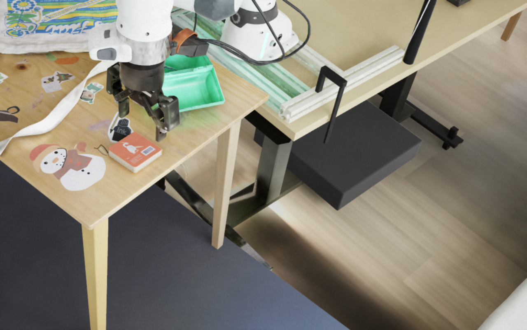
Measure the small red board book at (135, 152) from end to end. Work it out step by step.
Real span ≈ 7.1 cm
Opposite edges: (119, 141), (150, 162)
Apparent span = √((150 - 119)² + (162 - 141)²) = 37 px
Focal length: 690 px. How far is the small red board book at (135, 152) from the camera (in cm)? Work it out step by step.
Distance = focal length · real span / apparent span = 690 · 7.1 / 37 = 132.4 cm
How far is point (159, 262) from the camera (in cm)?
175.2
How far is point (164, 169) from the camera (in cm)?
125.9
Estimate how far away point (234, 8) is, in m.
1.100
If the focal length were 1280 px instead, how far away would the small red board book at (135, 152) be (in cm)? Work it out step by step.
Distance = focal length · real span / apparent span = 1280 · 7.1 / 37 = 245.6 cm
